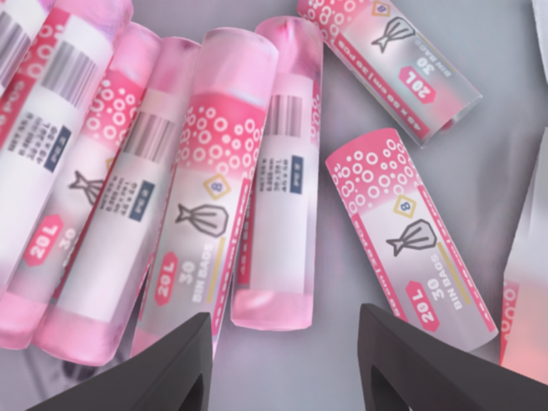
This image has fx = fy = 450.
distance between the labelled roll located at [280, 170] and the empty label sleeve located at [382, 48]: 0.06 metres
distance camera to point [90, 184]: 0.15 metres
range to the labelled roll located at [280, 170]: 0.16 metres
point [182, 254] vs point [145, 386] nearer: Point [145, 386]
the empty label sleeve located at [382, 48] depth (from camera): 0.17 metres
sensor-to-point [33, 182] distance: 0.13 metres
